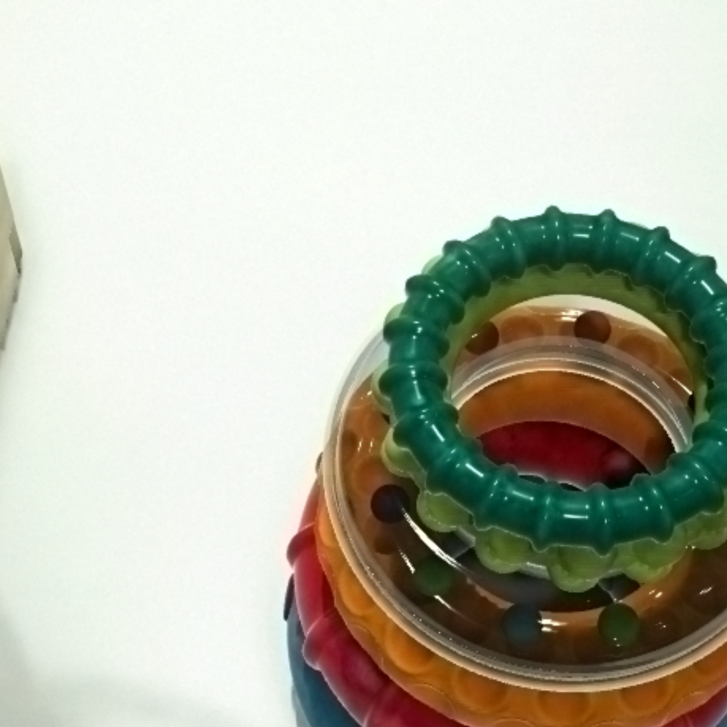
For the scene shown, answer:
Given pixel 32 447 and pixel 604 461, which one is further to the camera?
pixel 32 447

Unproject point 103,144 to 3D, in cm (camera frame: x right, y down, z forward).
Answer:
(-6.9, -5.8, 46.3)

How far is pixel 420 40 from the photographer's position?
48.3cm

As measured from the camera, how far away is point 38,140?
464mm

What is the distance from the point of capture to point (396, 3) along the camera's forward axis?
491mm

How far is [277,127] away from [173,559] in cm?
12.9

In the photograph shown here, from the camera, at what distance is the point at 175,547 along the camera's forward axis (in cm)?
39.9

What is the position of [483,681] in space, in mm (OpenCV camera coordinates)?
(21, 55, 305)

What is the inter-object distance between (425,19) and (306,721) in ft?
0.68

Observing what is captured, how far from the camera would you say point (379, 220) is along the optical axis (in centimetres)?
45.0

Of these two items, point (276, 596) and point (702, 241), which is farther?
point (702, 241)

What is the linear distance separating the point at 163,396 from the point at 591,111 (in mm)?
141

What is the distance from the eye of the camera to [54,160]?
46.0 centimetres

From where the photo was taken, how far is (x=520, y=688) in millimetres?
301

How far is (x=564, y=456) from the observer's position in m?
0.36

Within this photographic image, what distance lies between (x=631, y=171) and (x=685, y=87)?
34 millimetres

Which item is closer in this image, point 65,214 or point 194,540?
point 194,540

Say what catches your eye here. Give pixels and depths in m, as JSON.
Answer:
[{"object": "green ring", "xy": [433, 439], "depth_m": 0.275}]
